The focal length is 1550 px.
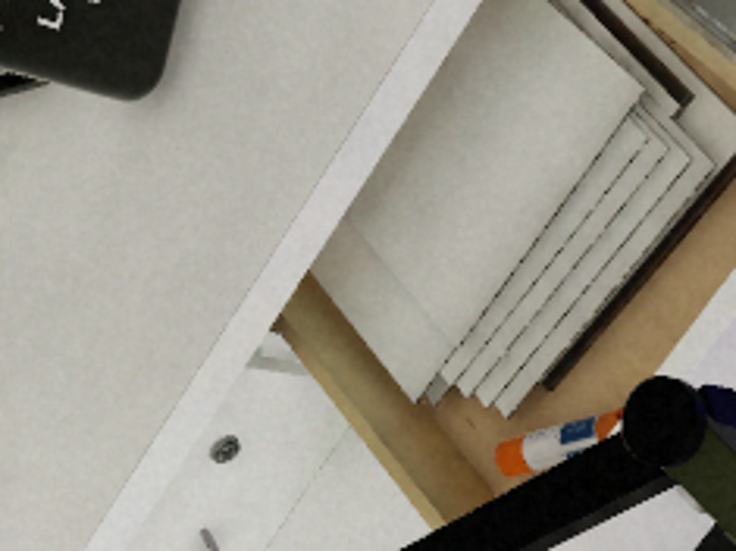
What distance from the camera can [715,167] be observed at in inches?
39.11

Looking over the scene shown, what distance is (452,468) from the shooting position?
1.091m

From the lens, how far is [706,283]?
3.286ft

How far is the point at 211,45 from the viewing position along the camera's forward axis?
3.744ft

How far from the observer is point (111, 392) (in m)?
1.158

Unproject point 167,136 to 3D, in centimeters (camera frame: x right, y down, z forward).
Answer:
(-14.5, -10.2, 116.0)

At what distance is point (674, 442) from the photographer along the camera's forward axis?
0.507 metres

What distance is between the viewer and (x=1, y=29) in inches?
41.38

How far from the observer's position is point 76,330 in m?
1.199

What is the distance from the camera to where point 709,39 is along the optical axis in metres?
0.951
